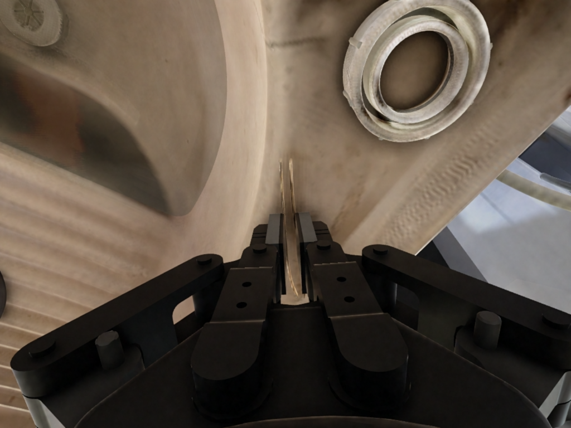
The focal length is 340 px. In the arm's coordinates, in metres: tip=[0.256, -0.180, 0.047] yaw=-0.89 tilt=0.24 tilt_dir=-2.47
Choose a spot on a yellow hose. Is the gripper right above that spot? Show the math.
Yellow hose: pixel (533, 189)
Spot straight below the gripper: (290, 223)
Error right in the picture ~ 0.294 m
Error up in the picture ~ -0.116 m (measured in the arm's xy plane; from this camera angle, the point appears above the landing spot)
Picture right, in the arm's axes = (cos(yaw), sin(yaw)) = (cos(-0.89), sin(-0.89)) = (0.629, -0.777)
Picture up, in the arm's axes = (-sin(yaw), cos(yaw)) = (0.777, 0.629)
Move = error right * picture right + error up * picture up = 0.294 * (0.629, -0.777) + (-0.116) * (0.777, 0.629) = (0.095, -0.301) m
Target = tip + move = (0.256, -0.180) + (0.095, -0.301) = (0.351, -0.481) m
Length of the move = sqrt(0.095**2 + (-0.301)**2) = 0.316 m
Lined up (within 0.02 m)? 0.316 >= 0.02, so no
